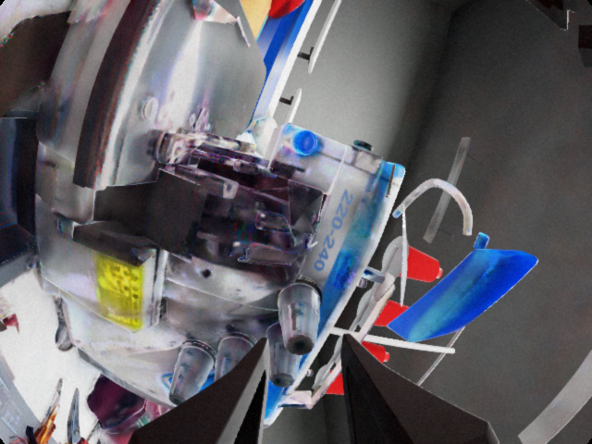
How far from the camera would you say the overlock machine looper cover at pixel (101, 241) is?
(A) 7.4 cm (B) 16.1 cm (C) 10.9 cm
(C)
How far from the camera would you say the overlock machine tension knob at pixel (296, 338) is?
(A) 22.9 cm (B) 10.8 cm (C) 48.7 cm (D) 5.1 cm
(B)
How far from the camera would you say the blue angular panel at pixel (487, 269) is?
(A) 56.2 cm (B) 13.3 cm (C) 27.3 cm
(B)
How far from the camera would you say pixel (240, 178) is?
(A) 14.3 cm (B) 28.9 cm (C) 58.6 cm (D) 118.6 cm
(A)
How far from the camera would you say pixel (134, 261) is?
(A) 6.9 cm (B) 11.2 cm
(B)
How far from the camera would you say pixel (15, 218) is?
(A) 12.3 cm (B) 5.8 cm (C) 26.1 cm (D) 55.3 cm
(A)
